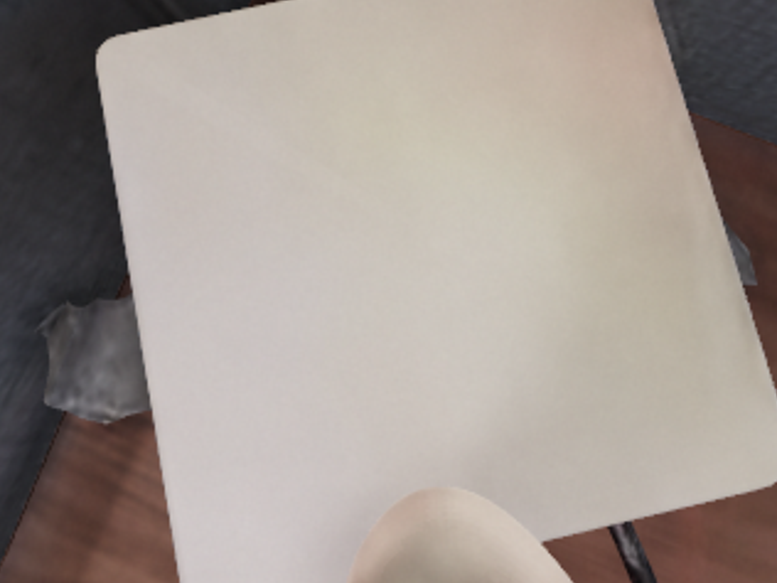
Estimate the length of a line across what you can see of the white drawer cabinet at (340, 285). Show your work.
Physical size ≈ 14.5 cm
Endpoints: (140, 334), (712, 196)
Size in pixels = √((712 - 140)² + (334 - 196)²) = 588 px
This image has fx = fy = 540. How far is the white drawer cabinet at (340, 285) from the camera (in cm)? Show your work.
Depth = focal length · physical size / size in pixels = 540 · 14.5 / 588 = 13.3 cm
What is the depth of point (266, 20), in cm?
14.2
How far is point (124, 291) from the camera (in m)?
0.232
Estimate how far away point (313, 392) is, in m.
0.128
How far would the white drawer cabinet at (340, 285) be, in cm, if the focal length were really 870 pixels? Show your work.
Depth = focal length · physical size / size in pixels = 870 · 14.5 / 588 = 21.5 cm
